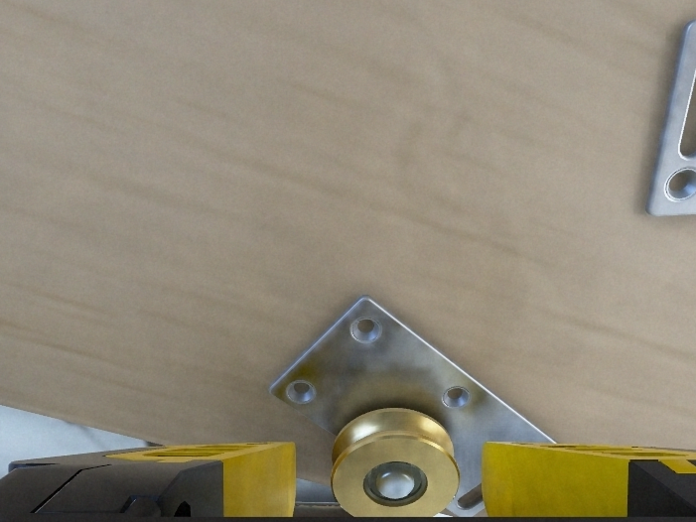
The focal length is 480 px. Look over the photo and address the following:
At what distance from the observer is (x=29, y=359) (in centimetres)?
11.8

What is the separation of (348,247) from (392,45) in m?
0.041

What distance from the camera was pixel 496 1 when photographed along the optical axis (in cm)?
8.4

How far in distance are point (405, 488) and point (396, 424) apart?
0.051ft

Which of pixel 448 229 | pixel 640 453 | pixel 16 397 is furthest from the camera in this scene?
pixel 16 397

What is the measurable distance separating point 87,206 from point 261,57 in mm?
48

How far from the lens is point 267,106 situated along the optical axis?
9.2 cm

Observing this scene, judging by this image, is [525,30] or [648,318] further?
[648,318]

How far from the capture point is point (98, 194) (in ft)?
0.327

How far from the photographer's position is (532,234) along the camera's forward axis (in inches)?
4.05

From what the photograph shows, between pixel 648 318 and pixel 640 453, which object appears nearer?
pixel 640 453

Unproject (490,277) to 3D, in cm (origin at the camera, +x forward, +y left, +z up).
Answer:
(10.8, -3.2, -0.4)

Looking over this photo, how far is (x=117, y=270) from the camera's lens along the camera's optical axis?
0.352 feet

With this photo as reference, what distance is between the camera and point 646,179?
0.098 meters

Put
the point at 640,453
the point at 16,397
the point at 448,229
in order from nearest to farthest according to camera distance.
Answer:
the point at 640,453 < the point at 448,229 < the point at 16,397

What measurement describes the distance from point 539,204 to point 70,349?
0.371 ft

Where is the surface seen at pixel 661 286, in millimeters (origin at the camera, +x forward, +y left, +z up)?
(108, -71, -6)

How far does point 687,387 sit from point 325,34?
12.0 cm

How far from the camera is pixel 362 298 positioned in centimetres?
10.8

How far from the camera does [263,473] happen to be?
8.4cm

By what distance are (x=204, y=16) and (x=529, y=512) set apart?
109 mm

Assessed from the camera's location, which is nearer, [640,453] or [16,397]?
[640,453]

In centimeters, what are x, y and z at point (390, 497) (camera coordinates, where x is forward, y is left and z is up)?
(11.7, -1.0, -5.7)
